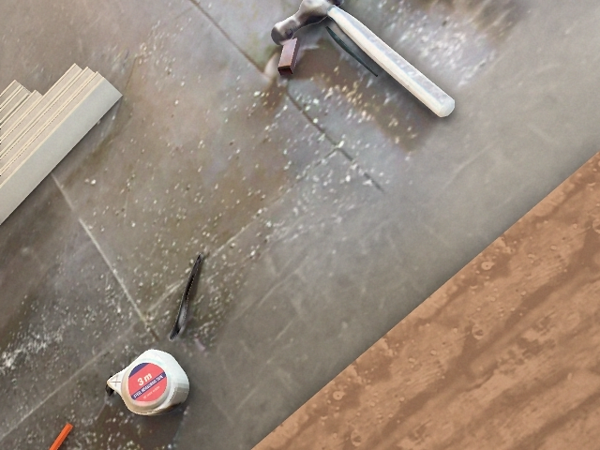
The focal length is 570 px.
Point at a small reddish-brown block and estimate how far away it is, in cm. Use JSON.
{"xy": [292, 45], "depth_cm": 67.4}
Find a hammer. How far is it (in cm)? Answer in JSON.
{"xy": [318, 8], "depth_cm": 66.6}
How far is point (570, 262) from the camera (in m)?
0.50
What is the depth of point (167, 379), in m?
0.56
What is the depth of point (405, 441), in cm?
49.2
